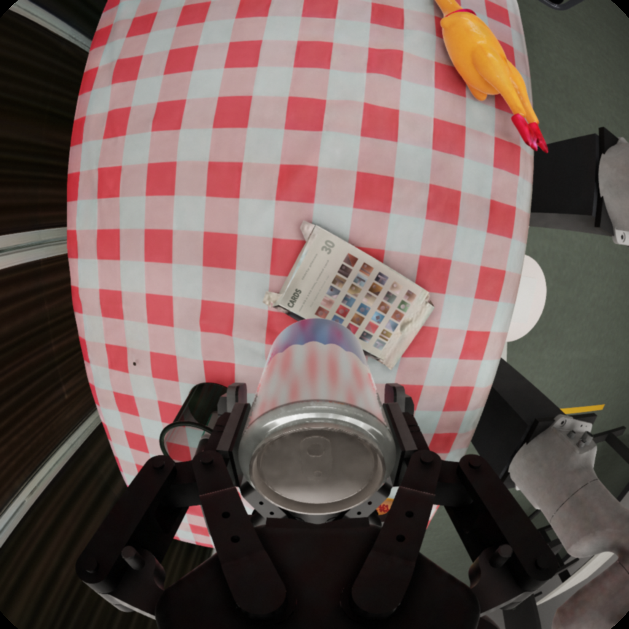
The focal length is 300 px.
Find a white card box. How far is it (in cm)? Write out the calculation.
Position in the image: (371, 295)
Edge pixels: (293, 266), (418, 332)
Apparent size = sqrt((418 - 293)^2 + (332 - 266)^2) = 141 px
Actual size: about 16.1 cm
Depth = focal length * actual size / apparent size = 300 * 16.1 / 141 = 34.3 cm
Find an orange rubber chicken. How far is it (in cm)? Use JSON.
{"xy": [474, 67], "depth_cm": 20.3}
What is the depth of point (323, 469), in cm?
10.6
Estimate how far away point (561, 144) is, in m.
0.34
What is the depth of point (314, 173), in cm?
28.9
